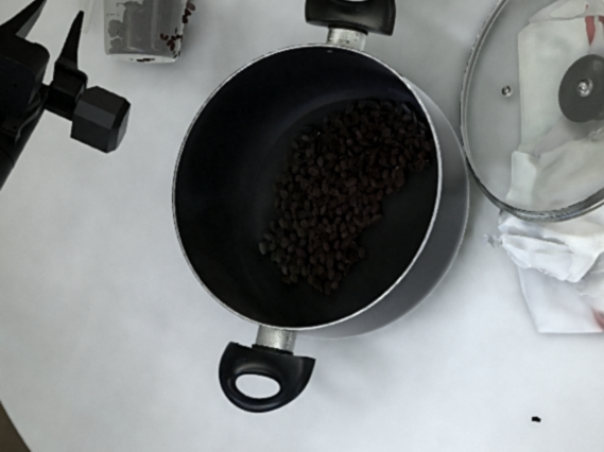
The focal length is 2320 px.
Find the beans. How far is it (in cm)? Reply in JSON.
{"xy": [350, 181], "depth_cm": 202.5}
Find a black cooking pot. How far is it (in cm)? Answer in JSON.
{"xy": [419, 255], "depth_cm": 189.3}
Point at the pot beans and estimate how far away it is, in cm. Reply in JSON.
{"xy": [348, 237], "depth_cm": 202.5}
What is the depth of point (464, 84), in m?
2.007
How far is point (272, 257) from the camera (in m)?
2.046
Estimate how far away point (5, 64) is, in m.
1.841
